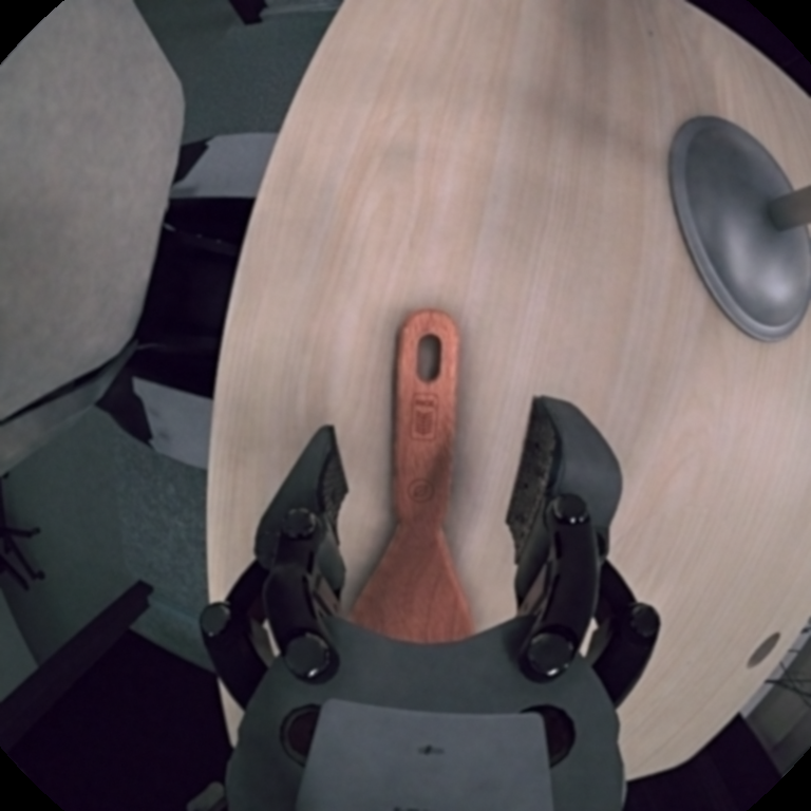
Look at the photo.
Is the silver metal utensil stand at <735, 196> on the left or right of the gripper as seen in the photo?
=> Pretty sure it's right.
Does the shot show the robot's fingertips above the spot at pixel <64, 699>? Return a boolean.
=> True.
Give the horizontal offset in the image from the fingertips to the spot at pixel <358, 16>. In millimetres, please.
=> From here, 42 mm left.
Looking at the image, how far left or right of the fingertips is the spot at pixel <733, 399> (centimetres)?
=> For the spot at pixel <733, 399>: 17.9 cm right.
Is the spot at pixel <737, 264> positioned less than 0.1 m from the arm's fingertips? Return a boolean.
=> False
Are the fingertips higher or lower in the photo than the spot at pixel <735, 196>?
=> The fingertips are lower in the photo.
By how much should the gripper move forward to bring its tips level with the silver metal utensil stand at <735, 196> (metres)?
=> 0.074 m along the approach axis.
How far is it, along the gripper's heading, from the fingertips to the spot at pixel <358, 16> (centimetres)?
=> Close to 14.7 cm.
